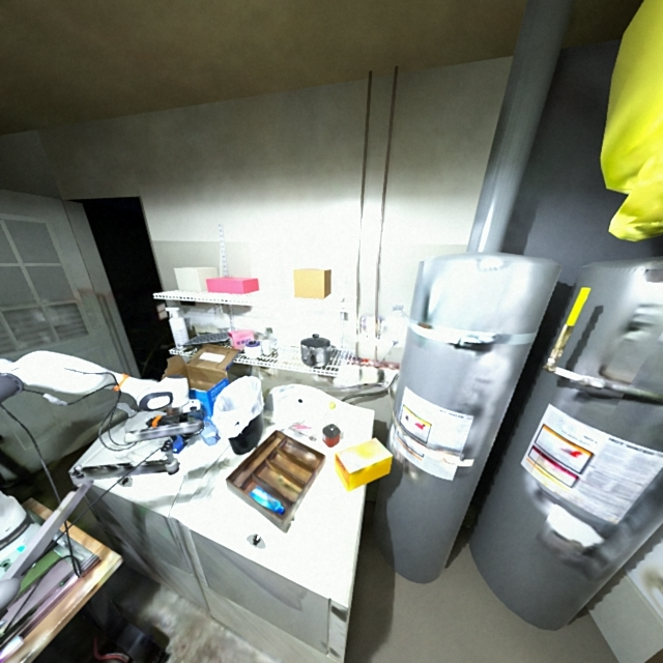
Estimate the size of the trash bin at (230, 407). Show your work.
True span ~ 35.6 cm
Edge pixels: (235, 381), (239, 454)
Span in the image = sqrt((239 - 235)**2 + (454 - 381)**2) = 73 px
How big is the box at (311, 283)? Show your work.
True span ~ 22.5 cm
Edge pixels: (293, 283), (331, 283)
Span in the image = 331 - 293 = 38 px
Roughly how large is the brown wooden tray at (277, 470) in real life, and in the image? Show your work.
True span ~ 31.3 cm
Edge pixels: (251, 451), (305, 495)
Span in the image = sqrt((305 - 251)**2 + (495 - 451)**2) = 70 px
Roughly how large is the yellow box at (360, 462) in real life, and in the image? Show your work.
True span ~ 24.4 cm
Edge pixels: (336, 474), (387, 450)
Span in the image = sqrt((387 - 336)**2 + (474 - 450)**2) = 56 px
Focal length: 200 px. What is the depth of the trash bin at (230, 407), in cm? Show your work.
Distance = focal length * true span / span in the image = 200 * 35.6 / 73 = 97.5 cm
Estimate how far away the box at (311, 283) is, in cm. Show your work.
Distance = focal length * true span / span in the image = 200 * 22.5 / 38 = 118.4 cm
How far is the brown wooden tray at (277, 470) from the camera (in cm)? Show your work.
Distance = focal length * true span / span in the image = 200 * 31.3 / 70 = 89.4 cm
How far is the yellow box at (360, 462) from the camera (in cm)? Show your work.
Distance = focal length * true span / span in the image = 200 * 24.4 / 56 = 87.1 cm
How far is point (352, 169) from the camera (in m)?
1.057
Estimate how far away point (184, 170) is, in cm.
125.7
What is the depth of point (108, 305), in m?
1.847
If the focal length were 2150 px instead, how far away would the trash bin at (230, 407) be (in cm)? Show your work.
Distance = focal length * true span / span in the image = 2150 * 35.6 / 73 = 1048.5 cm
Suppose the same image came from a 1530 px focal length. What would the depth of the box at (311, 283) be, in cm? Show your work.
Distance = focal length * true span / span in the image = 1530 * 22.5 / 38 = 905.9 cm
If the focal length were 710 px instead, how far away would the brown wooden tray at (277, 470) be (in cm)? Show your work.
Distance = focal length * true span / span in the image = 710 * 31.3 / 70 = 317.5 cm
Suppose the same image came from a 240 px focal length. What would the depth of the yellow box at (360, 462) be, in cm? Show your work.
Distance = focal length * true span / span in the image = 240 * 24.4 / 56 = 104.6 cm
